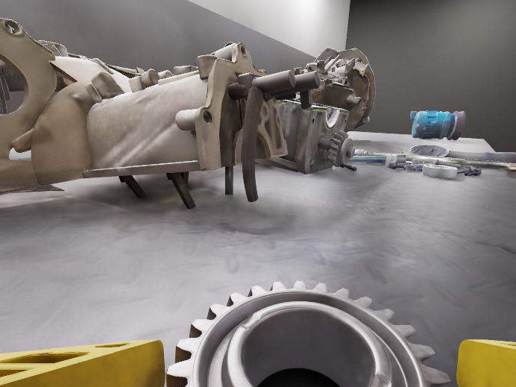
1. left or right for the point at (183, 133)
Left
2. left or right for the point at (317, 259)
Right
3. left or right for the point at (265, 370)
Left
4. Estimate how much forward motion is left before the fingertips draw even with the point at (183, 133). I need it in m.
0.146 m
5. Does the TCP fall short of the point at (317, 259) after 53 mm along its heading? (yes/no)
Yes
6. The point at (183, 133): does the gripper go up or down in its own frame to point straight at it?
Up
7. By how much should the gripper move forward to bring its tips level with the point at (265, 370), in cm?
0.9 cm
